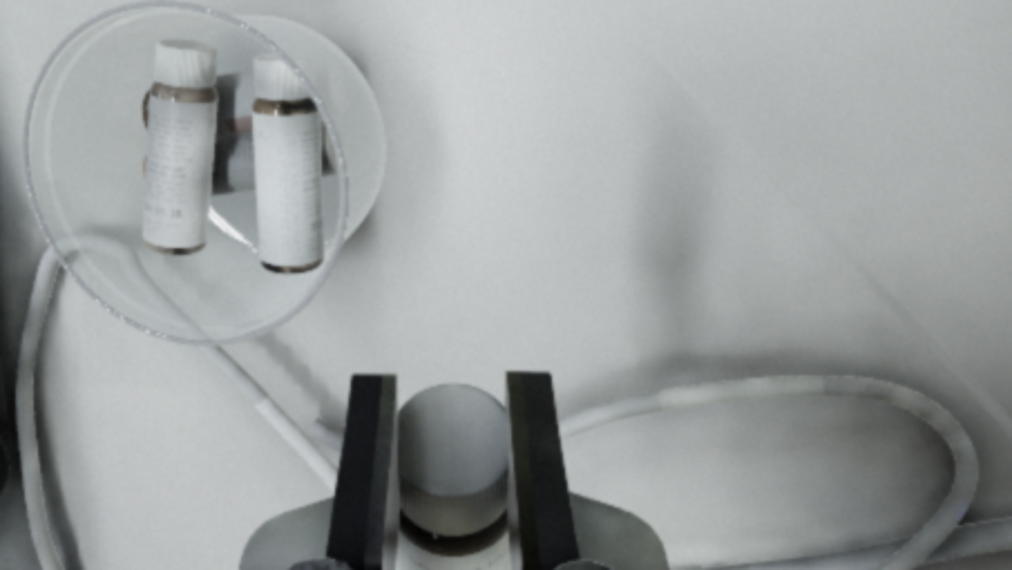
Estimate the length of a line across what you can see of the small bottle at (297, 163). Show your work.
Physical size ~ 2.3 cm
Edges: (255, 165), (321, 162)
Size in pixels = sqrt((321 - 255)**2 + (165 - 162)**2) = 66 px
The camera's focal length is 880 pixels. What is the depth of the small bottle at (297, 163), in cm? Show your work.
Depth = focal length * physical size / size in pixels = 880 * 2.3 / 66 = 30.7 cm
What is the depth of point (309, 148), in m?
0.31
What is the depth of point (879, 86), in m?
0.31
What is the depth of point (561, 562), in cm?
11.2
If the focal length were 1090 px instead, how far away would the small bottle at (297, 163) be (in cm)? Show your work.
Depth = focal length * physical size / size in pixels = 1090 * 2.3 / 66 = 38.0 cm
